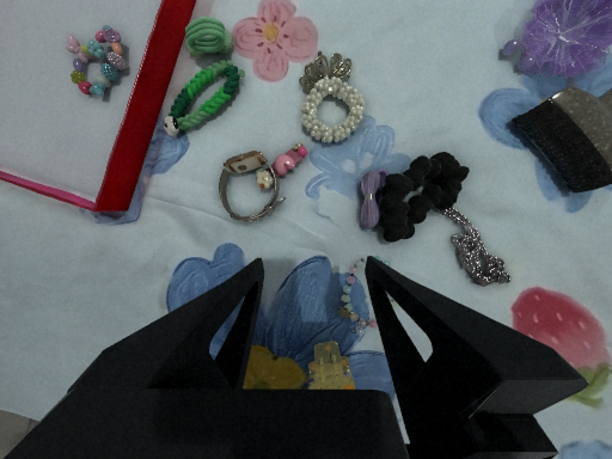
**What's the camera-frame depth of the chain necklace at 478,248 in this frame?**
177 millimetres.

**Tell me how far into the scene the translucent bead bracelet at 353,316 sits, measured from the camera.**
172 millimetres.

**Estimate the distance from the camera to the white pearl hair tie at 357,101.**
169 millimetres.

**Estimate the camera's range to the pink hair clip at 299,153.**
177 millimetres.

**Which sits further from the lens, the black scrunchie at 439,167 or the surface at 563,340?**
The surface at 563,340.

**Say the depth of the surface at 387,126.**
179 millimetres.

